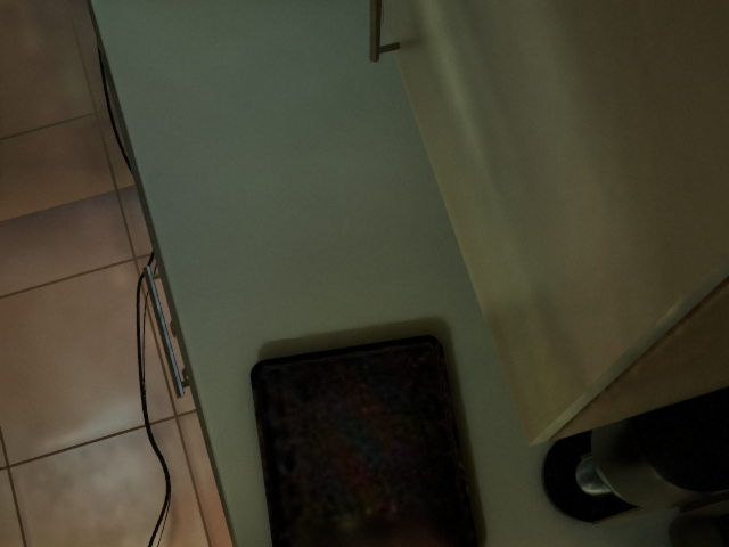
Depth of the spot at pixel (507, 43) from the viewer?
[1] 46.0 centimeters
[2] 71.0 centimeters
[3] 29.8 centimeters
[2]
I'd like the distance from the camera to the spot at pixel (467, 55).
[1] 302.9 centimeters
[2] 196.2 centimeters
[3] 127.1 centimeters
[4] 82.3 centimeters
[4]
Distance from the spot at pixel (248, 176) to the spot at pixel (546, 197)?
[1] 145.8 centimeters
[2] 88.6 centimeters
[2]
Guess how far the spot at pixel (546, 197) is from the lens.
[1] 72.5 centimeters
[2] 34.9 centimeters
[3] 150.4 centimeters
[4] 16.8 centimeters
[1]
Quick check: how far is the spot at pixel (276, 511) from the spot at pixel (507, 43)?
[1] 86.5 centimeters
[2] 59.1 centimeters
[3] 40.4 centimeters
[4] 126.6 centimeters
[1]
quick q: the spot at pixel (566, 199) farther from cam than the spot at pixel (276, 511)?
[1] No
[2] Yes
[1]
